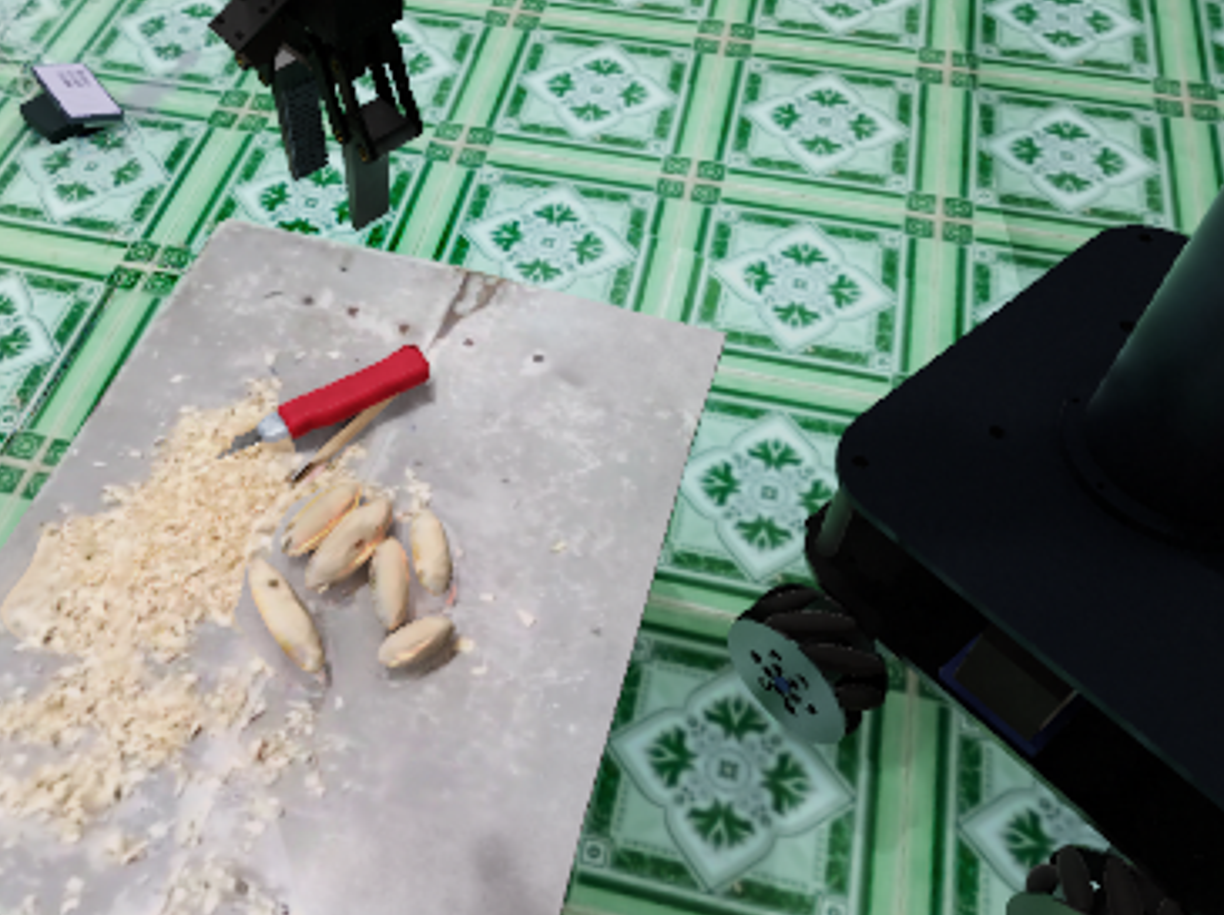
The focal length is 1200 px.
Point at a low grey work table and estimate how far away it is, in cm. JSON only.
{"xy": [407, 849], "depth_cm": 80.3}
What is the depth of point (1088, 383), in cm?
103.1
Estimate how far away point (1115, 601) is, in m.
0.919
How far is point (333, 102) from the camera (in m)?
0.591
